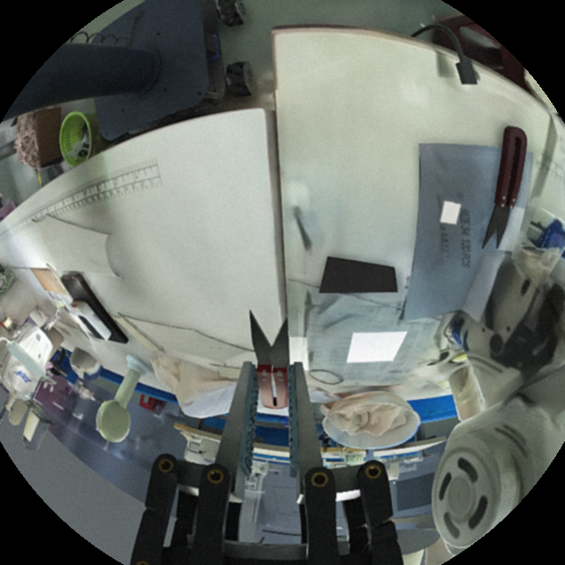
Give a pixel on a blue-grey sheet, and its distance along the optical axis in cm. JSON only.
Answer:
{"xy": [444, 251], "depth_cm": 15.6}

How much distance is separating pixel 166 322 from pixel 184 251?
0.419 ft

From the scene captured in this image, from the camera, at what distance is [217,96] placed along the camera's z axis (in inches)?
20.70

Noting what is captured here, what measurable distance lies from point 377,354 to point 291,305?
0.471 ft

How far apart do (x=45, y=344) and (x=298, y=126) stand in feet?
1.636

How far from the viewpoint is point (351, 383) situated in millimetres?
332

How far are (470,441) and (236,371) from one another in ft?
0.969

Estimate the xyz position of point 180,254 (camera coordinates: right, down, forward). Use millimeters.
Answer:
(-87, -24, 177)

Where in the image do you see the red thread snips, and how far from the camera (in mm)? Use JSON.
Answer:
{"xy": [280, 357], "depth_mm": 107}

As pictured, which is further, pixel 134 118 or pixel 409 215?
pixel 134 118

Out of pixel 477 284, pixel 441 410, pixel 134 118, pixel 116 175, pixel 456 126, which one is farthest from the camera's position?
pixel 441 410

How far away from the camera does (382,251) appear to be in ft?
0.558

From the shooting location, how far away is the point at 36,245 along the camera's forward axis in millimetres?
199

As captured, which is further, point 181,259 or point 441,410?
point 441,410

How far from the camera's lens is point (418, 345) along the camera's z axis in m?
0.246

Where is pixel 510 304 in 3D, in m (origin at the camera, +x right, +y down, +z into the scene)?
(0.185, 0.018, 0.113)

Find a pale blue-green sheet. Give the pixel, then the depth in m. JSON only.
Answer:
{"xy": [348, 342], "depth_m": 0.254}

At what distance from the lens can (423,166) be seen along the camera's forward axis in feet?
0.384

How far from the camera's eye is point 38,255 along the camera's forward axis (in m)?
0.214

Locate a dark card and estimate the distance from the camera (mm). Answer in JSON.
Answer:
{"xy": [378, 275], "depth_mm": 183}

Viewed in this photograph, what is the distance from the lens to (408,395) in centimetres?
37.0
